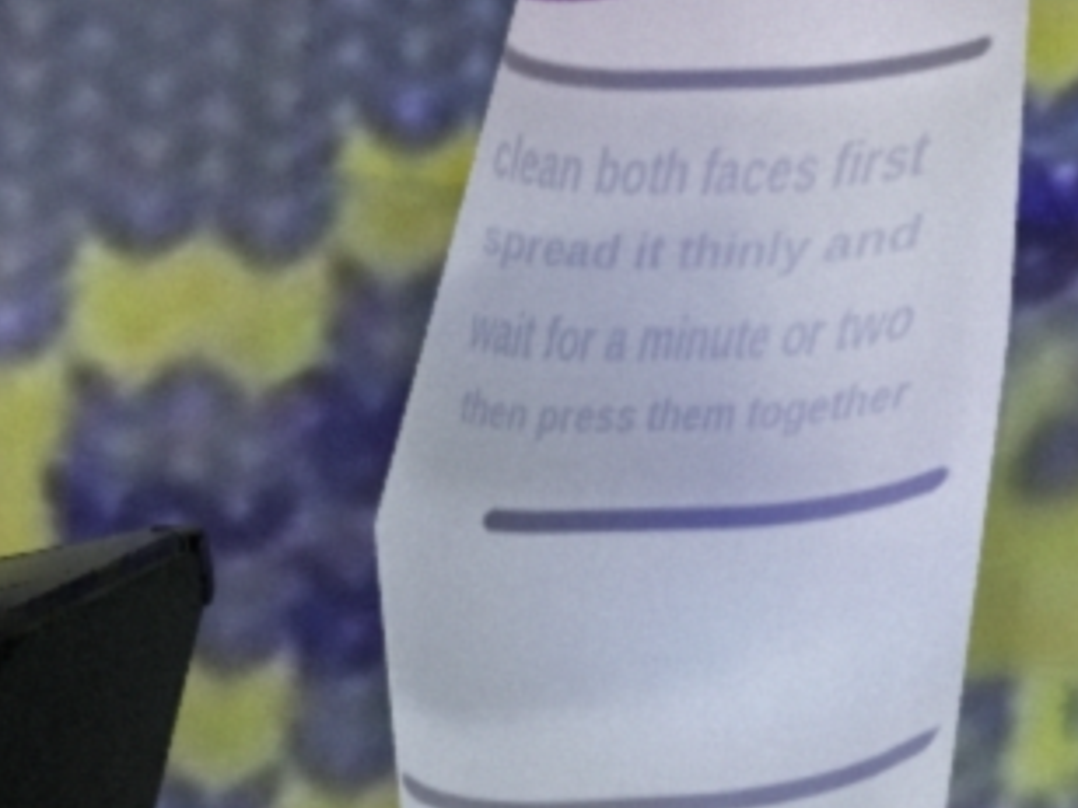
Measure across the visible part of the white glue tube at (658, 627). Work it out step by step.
True span ≈ 4.3 cm
Edges: (381, 615), (965, 642)
Span in pixels = √((965 - 381)² + (642 - 615)²) = 585 px
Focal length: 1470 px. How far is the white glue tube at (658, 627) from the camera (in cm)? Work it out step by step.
Distance = focal length · true span / span in pixels = 1470 · 4.3 / 585 = 10.8 cm
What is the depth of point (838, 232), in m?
0.10
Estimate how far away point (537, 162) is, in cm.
10.0
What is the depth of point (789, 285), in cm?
10.0
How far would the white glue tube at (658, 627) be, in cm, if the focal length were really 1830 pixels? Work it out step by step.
Distance = focal length · true span / span in pixels = 1830 · 4.3 / 585 = 13.5 cm
